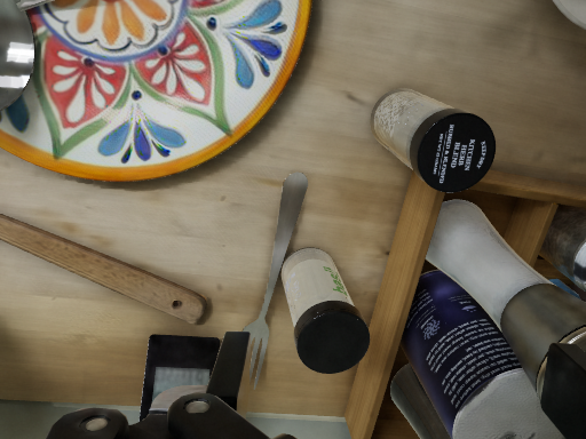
(1) Relative to the camera, is the wooden spoon seen at (150, 290) farther off than the point at (87, 65)? True or false?
Solution: true
(2) Need depth of the spice bottle seen at (317, 269) from the camera. In cm, please.
Solution: 40.7cm
(3) Estimate depth: the point at (339, 365). In cm, please.
Solution: 36.4cm
(4) The point at (297, 343) or the point at (247, 161), which one's closer?
Solution: the point at (297, 343)
(5) how far away is the metal utensil seen at (297, 178) from the camera in this shot
In cm, please.
Solution: 41.9cm
